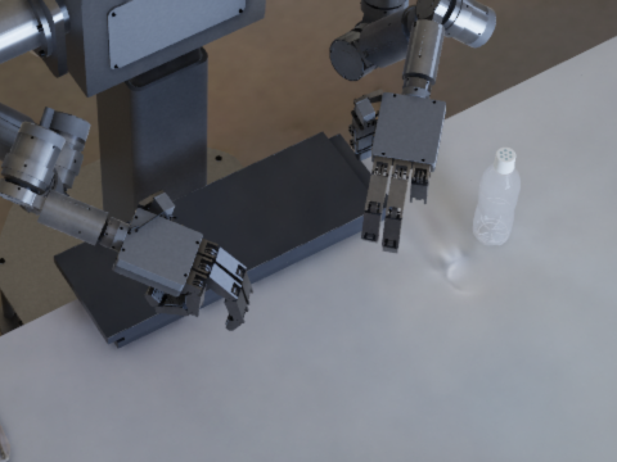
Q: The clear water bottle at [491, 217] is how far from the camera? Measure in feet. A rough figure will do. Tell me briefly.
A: It's roughly 12 feet from the lens.
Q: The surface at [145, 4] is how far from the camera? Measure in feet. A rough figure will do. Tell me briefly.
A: It's roughly 11 feet from the lens.
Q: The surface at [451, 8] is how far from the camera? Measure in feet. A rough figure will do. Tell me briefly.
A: It's roughly 11 feet from the lens.
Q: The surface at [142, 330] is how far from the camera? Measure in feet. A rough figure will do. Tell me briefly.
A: It's roughly 11 feet from the lens.
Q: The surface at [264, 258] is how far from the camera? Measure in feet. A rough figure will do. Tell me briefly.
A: It's roughly 11 feet from the lens.
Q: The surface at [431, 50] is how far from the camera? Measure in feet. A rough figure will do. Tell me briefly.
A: It's roughly 11 feet from the lens.
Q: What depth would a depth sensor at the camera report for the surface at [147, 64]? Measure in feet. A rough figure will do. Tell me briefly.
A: The surface at [147, 64] sits about 11 feet away.
